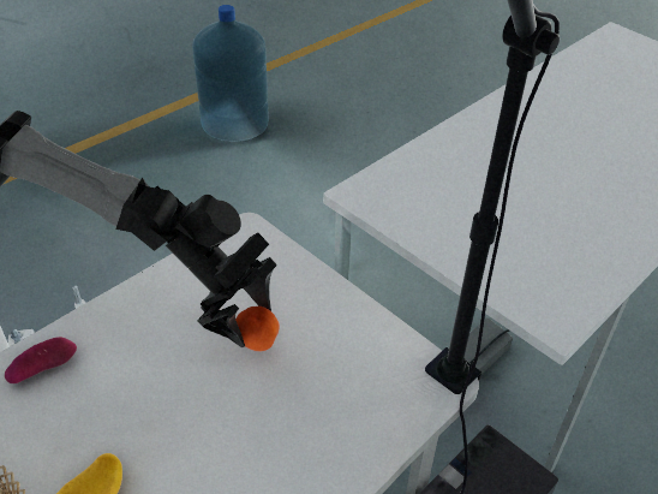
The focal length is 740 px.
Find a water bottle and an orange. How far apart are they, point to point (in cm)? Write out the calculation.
Water bottle: at (229, 47), depth ~ 268.3 cm
Orange: at (256, 338), depth ~ 118.6 cm
Offset across the image ~ 92.1 cm
Depth offset = 268.3 - 118.6 = 149.7 cm
Straight-line distance = sqrt(offset across the image**2 + depth offset**2) = sqrt(92.1**2 + 149.7**2) = 175.8 cm
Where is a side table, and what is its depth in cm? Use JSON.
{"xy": [634, 137], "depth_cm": 179.3}
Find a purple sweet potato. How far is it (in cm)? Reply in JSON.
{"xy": [55, 357], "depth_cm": 117.5}
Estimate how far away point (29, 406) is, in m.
1.14
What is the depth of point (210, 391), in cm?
118.2
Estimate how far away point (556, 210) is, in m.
1.57
